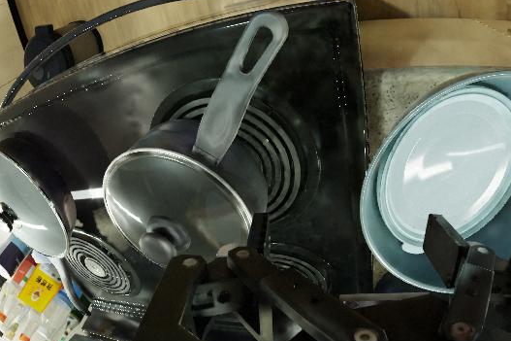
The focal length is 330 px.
Estimate how far the saucepan seen at [211, 132] sits to the left or right of the gripper tips. In m, please.
left: 0.100
How far is pixel [382, 149] laterally from where the fingertips are (m)?
right: 0.051
Where along the depth axis is the saucepan seen at [211, 132], counting from the camera (m)? Just the number.
0.277
Work out how far pixel [346, 197] is from the camera's viewpoint. In m, please. Just the number.
0.415
Approach-axis distance from fingertips to pixel [382, 149], please. In m, please. Just the number.
0.121
In the wrist camera, up or down from the end effector centerline, how far is the saucepan seen at [211, 132] (m)?
up: 0.028
